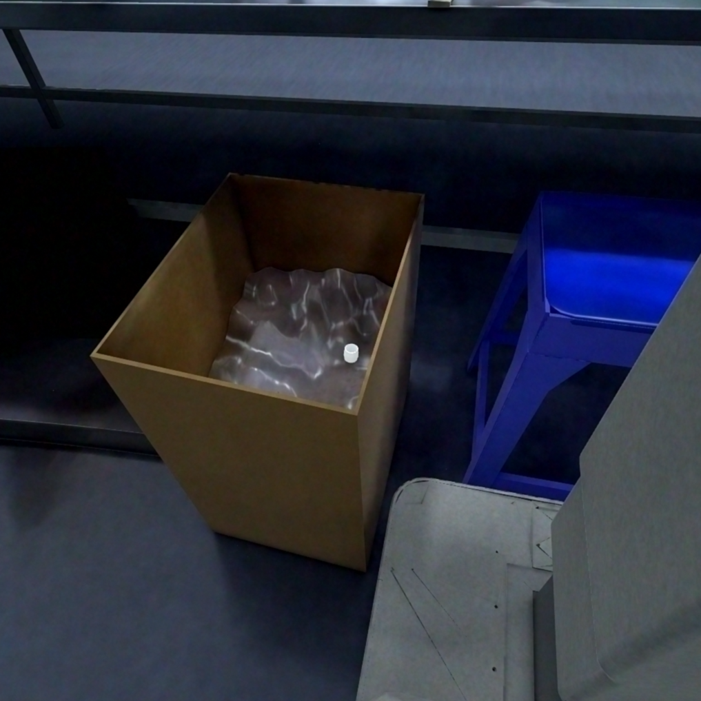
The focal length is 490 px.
The segment joining the cardboard box at [269, 457] and the blue stool at [635, 274] has a length of 20.0 inches.
In camera coordinates, the blue stool at [635, 274] has a depth of 24.2 inches.
The estimated distance from the spot at [163, 479] to the spot at [293, 217] is 22.9 inches.
Of the cardboard box at [269, 457] and the spot at [577, 198], the one nearer the lens is the cardboard box at [269, 457].
The spot at [495, 613] sits 23.2 inches from the camera.
